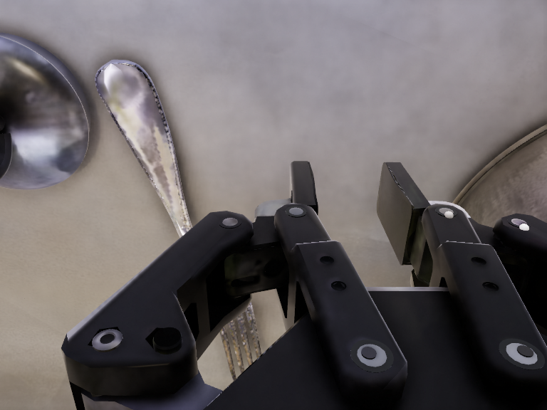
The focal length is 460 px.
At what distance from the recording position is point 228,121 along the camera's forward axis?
21.8 cm

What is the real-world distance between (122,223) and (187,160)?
0.057 meters

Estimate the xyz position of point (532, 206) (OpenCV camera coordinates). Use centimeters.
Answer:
(11.0, 0.1, 19.4)

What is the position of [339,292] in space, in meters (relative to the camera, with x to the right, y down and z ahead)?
(0.013, 0.017, 0.089)

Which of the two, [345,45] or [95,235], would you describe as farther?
[95,235]

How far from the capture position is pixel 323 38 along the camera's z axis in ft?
0.643

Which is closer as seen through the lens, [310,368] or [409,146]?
[310,368]

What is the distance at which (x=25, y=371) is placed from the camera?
31.4cm

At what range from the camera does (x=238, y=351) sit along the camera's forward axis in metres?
0.293

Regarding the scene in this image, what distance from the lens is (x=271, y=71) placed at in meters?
0.204

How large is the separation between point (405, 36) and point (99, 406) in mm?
180

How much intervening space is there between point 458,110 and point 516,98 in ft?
0.086

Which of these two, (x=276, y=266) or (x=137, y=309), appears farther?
(x=276, y=266)

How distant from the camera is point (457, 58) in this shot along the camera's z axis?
201 mm

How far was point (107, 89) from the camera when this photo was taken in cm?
20.5

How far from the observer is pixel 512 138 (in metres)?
0.224

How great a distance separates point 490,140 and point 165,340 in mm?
199
